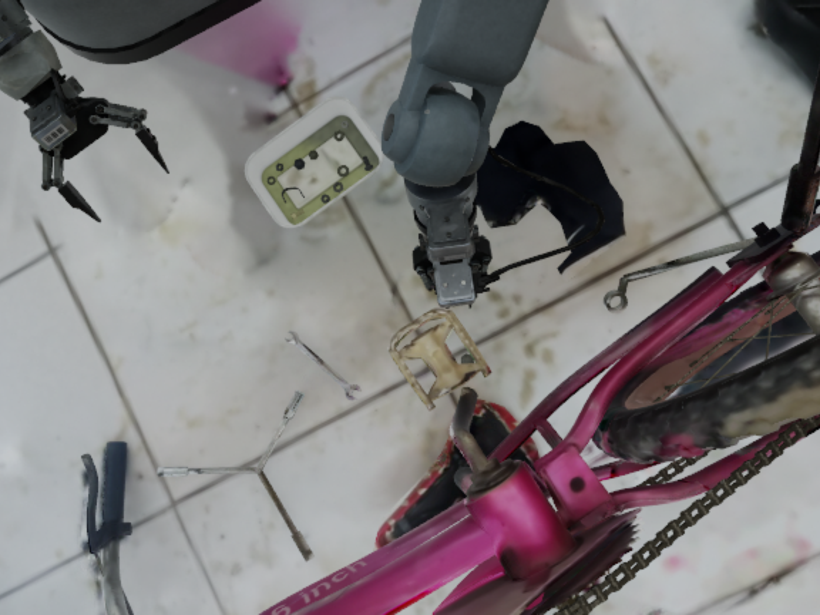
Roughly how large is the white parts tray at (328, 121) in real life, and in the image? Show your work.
Actual size ~ 18.7 cm
Edges: (260, 201), (367, 123)
Size in pixels = sqrt((367 - 260)**2 + (201 - 123)**2) = 132 px
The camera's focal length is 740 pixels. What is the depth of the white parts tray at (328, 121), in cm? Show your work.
Depth = focal length * actual size / size in pixels = 740 * 18.7 / 132 = 104.8 cm
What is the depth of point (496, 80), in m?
0.680
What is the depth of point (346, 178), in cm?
108.1
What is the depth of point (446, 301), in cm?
82.4
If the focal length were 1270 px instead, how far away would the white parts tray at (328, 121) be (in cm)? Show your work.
Depth = focal length * actual size / size in pixels = 1270 * 18.7 / 132 = 179.9 cm
